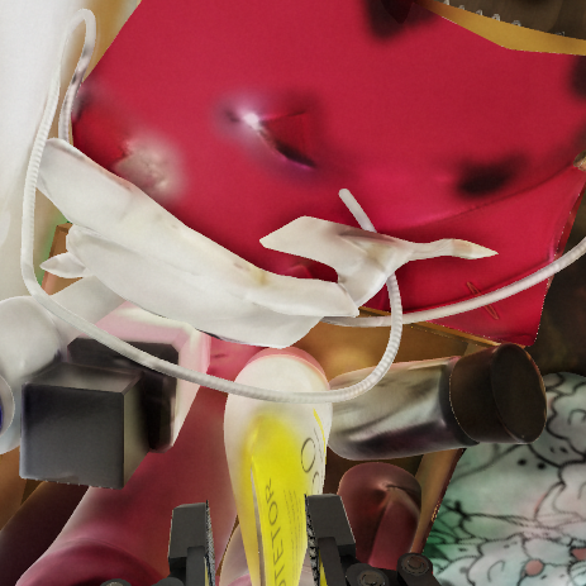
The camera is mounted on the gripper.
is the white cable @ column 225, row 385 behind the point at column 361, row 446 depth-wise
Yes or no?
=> no
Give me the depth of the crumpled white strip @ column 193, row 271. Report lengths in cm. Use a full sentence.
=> In this image, the depth of the crumpled white strip @ column 193, row 271 is roughly 26.3 centimetres.
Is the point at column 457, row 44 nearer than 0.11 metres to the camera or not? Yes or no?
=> no
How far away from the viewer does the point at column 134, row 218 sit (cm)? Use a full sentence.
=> Measured from the camera, the point at column 134, row 218 is 25.7 centimetres away.
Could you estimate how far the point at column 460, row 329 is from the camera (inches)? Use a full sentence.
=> The point at column 460, row 329 lies at roughly 11.1 inches from the camera.
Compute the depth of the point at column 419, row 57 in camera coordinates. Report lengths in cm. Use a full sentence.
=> Along the camera's viewing axis, the point at column 419, row 57 is 26.0 centimetres out.
